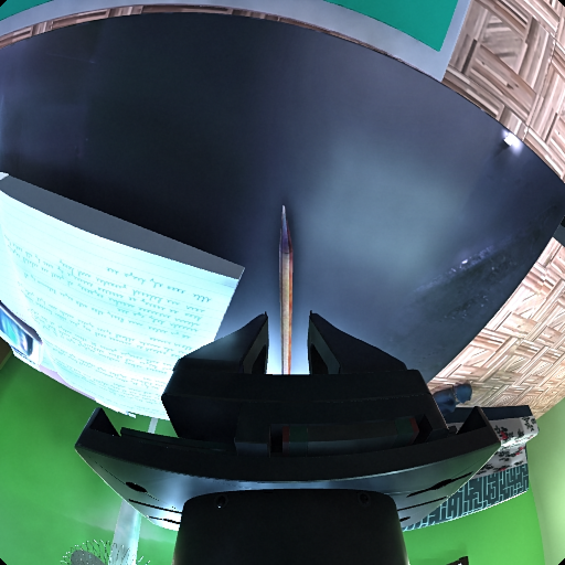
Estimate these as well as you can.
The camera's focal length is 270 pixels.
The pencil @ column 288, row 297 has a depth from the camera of 17.7 centimetres.
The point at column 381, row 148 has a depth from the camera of 12.4 centimetres.
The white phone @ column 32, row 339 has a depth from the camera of 18.6 centimetres.
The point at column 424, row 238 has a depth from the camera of 15.2 centimetres.
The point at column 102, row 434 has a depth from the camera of 4.4 centimetres.
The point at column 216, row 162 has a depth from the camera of 13.5 centimetres.
